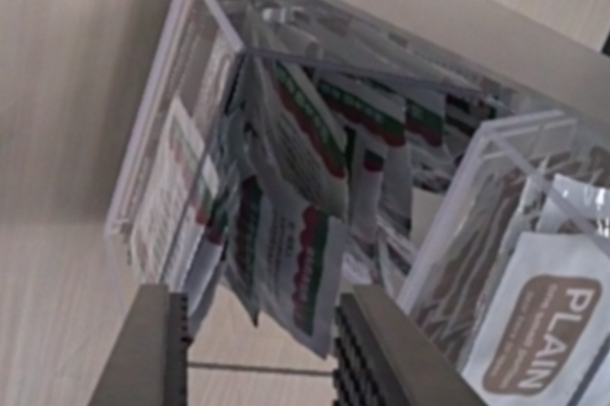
Input: how far are the fingertips from the container at <211, 4>?
(A) 180 millimeters
(B) 90 millimeters
(C) 45 millimeters
Output: A
Input: left shift needed to align gripper with the white storage rack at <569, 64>?
(A) Yes
(B) No
Output: B
Input: To line the hand up with the point at <281, 64>, how far left or right, and how far up or down?
(A) right 19 millimeters, up 32 millimeters
(B) right 19 millimeters, down 32 millimeters
Output: A
Input: Sighting down the gripper, is the white sachet at <193, 224> within 30 millimeters of that line?
(A) Yes
(B) No
Output: A
Input: Estimate the distance from the fingertips to the point at <202, 209>.
(A) 79 millimeters
(B) 144 millimeters
(C) 43 millimeters
Output: B
Input: Need the vertical delta between the gripper's pointing axis and the white storage rack in gripper coordinates.
(A) down 28 millimeters
(B) up 28 millimeters
Output: B
Input: Suppose you drive the end effector forward by 100 millimeters. Would you still come up short of the white sachet at <193, 224>?
(A) No
(B) Yes
Output: B
